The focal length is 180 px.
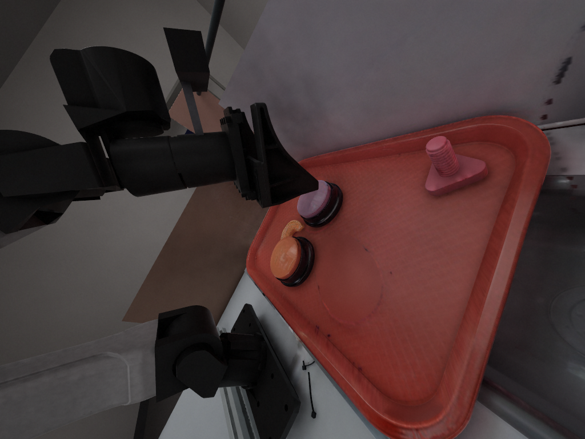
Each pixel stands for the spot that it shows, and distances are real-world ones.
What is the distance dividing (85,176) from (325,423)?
13.67 inches

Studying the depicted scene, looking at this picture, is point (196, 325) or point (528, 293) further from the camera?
point (196, 325)

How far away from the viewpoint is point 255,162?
18.3 cm

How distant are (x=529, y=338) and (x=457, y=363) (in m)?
0.088

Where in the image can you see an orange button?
(287, 254)

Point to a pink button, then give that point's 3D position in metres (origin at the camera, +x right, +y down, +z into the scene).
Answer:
(324,204), at (0.050, -0.024, 0.288)

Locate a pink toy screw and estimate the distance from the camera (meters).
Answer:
(451, 165), 0.175 meters

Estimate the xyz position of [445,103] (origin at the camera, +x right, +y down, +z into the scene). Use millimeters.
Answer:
(159, -121, 190)

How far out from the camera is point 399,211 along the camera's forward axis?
0.728 ft

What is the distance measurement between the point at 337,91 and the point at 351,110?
33 mm

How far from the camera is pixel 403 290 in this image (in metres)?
0.183

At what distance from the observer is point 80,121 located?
0.488 feet

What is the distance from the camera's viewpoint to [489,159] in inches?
6.93

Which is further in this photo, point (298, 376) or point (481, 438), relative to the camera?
point (298, 376)

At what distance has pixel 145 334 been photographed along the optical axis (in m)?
0.206

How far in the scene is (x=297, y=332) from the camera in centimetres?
24.0

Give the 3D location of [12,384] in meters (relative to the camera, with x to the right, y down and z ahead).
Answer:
(-0.229, 0.135, 0.149)

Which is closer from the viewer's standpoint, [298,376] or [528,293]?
[528,293]

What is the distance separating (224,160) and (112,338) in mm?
228

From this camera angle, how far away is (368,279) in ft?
0.705
